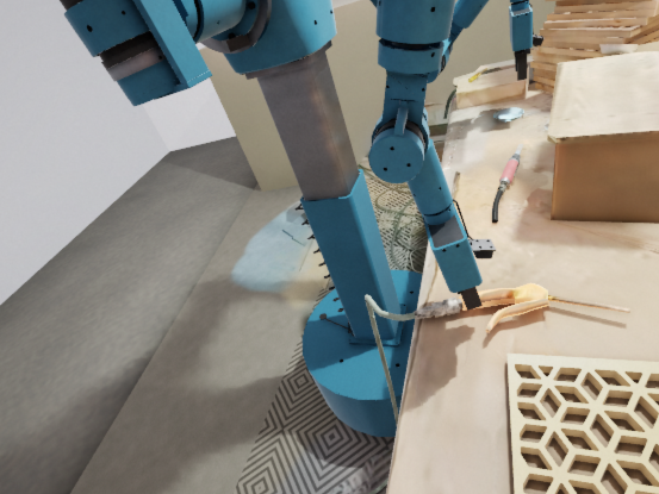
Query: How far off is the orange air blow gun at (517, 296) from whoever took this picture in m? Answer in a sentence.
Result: It's 0.583m away.
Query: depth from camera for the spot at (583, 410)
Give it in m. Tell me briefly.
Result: Somewhere near 0.446m.
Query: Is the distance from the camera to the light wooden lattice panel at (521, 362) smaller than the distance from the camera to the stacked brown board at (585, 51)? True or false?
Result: True
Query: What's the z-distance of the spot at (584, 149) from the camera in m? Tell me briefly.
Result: Roughly 0.652m from the viewpoint.
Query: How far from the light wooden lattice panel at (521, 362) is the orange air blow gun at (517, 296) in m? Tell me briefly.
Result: Around 0.112m.
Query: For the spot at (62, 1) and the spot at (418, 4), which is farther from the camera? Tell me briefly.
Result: Farther: the spot at (62, 1)
